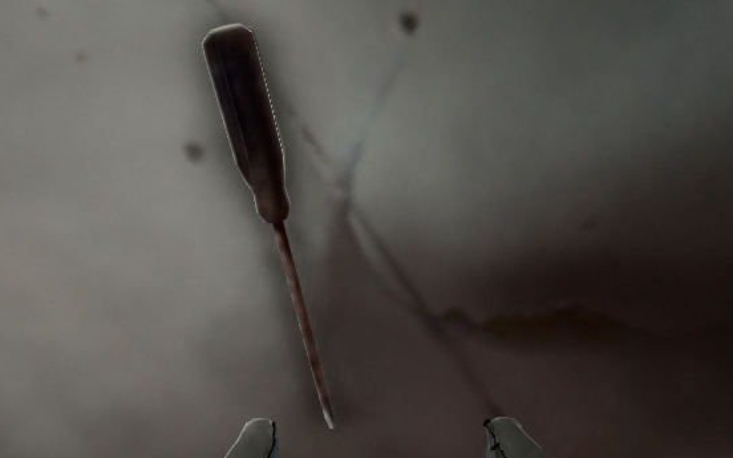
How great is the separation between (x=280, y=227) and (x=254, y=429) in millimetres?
98

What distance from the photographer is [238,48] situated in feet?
0.675

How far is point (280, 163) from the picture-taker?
0.731ft

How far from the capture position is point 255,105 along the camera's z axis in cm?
21.3

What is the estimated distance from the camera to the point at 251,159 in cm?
21.8

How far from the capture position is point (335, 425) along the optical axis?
0.885 ft

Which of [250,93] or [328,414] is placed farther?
[328,414]

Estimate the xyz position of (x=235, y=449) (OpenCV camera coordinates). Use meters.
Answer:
(-0.021, 0.036, 0.134)

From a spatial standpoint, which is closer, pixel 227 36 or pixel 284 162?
pixel 227 36

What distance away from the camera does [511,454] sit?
0.132 meters

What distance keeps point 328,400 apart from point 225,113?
102 mm

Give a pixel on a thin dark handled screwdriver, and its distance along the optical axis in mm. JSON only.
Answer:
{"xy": [235, 100], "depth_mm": 211}

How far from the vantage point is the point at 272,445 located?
13.7 centimetres

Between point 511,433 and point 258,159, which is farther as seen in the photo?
point 258,159

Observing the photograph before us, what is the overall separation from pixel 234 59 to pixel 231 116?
0.053 feet

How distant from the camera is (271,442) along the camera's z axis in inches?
5.42

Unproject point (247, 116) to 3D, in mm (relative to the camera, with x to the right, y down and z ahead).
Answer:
(-31, -29, 213)
